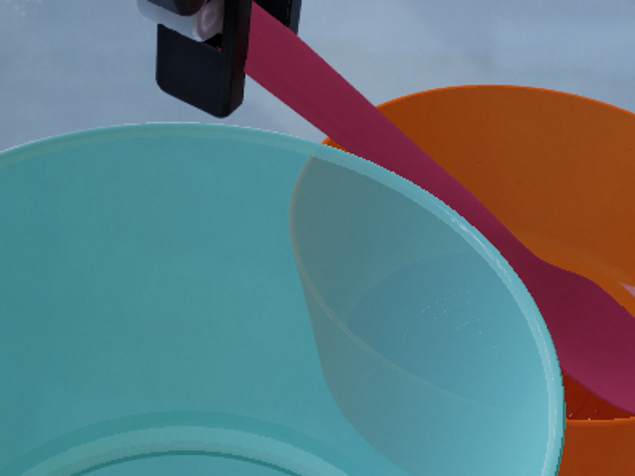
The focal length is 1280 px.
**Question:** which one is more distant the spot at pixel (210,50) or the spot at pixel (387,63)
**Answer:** The spot at pixel (387,63).

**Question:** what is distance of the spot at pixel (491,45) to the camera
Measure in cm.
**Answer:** Depth: 44.9 cm.

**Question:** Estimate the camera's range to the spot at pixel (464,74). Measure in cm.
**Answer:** Estimated at 43.6 cm.

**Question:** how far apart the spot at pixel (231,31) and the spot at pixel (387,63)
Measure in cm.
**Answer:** approx 14.9 cm

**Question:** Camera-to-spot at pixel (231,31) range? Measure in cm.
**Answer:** The camera is 29.5 cm from the spot at pixel (231,31).

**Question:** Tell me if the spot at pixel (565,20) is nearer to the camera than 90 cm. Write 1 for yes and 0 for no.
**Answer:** 1

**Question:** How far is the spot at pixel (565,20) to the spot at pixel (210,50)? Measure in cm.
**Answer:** Somewhere around 20.1 cm.

